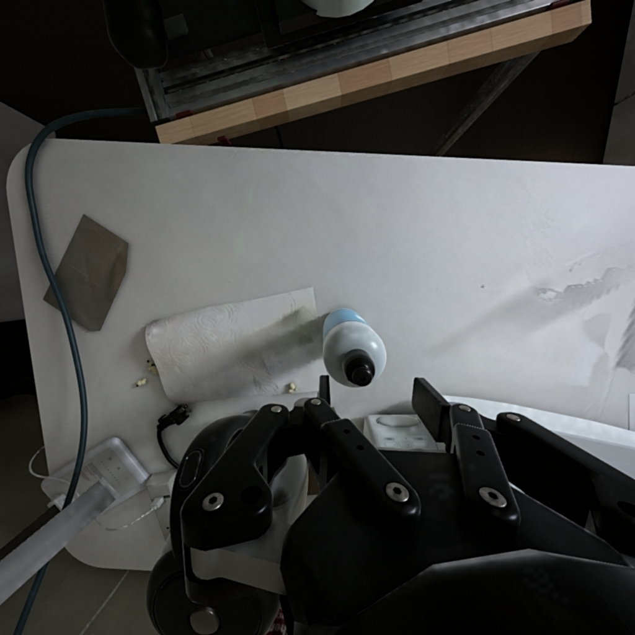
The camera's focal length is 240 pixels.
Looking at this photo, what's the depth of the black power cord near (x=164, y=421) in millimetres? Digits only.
415
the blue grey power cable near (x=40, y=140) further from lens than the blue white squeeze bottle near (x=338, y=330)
yes
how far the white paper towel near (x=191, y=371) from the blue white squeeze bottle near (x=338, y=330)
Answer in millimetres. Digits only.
296
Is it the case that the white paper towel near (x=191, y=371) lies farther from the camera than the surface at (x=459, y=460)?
yes
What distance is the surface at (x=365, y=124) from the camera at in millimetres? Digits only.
1011
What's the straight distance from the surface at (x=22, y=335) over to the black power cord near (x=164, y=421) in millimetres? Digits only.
1438
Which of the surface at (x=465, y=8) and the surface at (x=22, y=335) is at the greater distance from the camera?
surface at (x=22, y=335)
